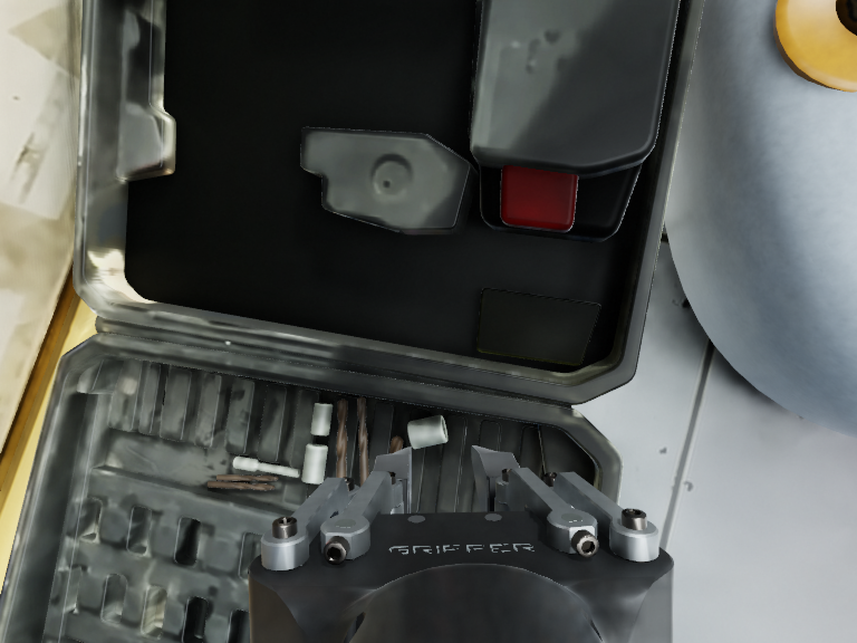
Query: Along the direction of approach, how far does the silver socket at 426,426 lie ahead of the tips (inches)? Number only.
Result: 1.0
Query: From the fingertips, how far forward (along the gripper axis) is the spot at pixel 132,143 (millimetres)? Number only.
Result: 75
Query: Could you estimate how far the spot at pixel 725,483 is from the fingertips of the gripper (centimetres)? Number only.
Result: 41.5
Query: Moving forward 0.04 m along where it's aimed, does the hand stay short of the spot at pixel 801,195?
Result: Yes
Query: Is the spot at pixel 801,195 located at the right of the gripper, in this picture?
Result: Yes
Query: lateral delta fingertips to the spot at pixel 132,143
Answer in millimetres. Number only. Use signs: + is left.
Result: +174
